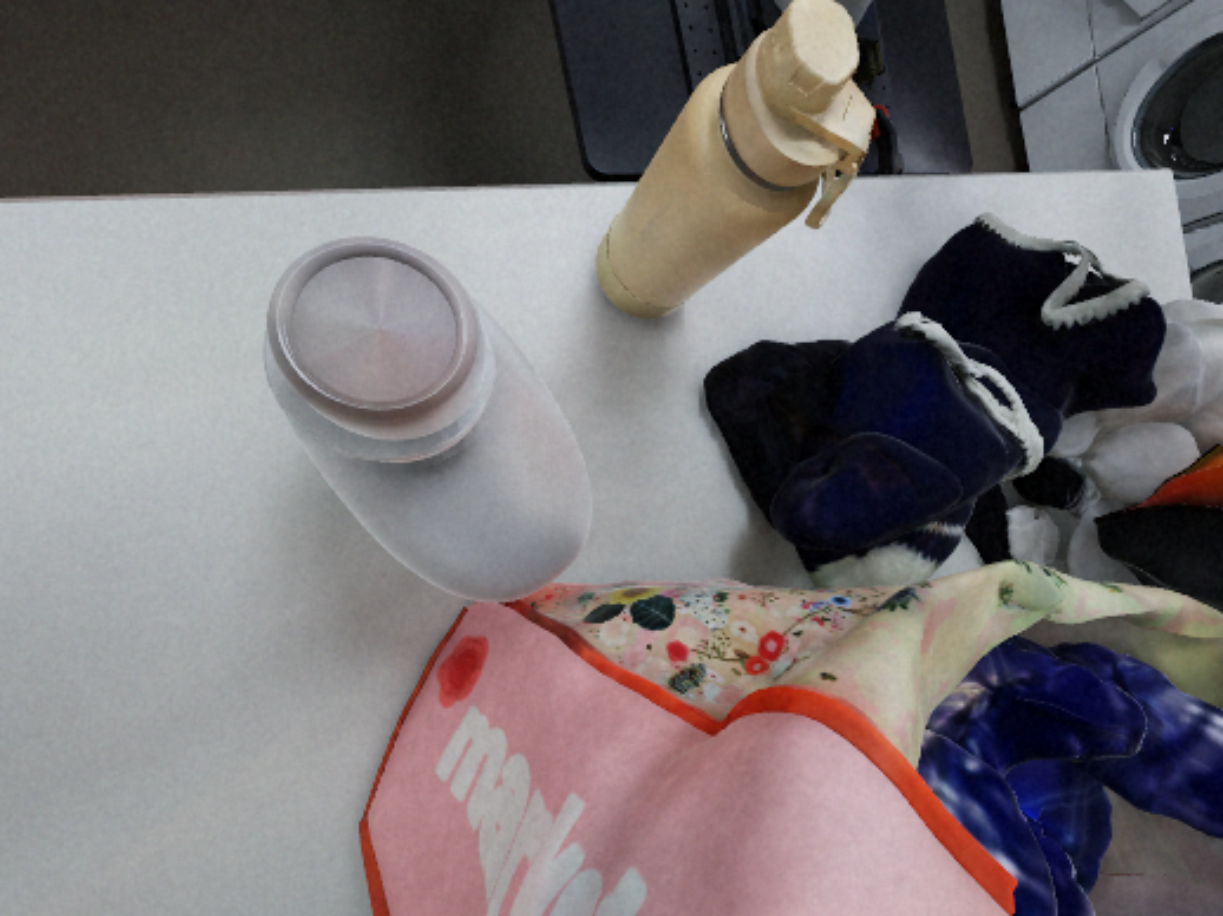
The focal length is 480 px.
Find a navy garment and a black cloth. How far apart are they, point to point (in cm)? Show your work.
Navy garment: at (914, 435), depth ≈ 40.6 cm
Black cloth: at (761, 442), depth ≈ 45.8 cm
Difference in the image plane ≈ 11.7 cm
Depth difference = 45.8 − 40.6 = 5.2 cm
Straight-line distance = √(difference in the image plane² + depth difference²) = √(11.7² + 5.2²) = 12.8 cm
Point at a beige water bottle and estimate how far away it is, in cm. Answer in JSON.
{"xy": [678, 246], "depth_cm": 31.5}
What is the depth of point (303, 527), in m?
0.354
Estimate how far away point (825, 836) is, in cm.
11.8
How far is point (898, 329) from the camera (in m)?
0.445
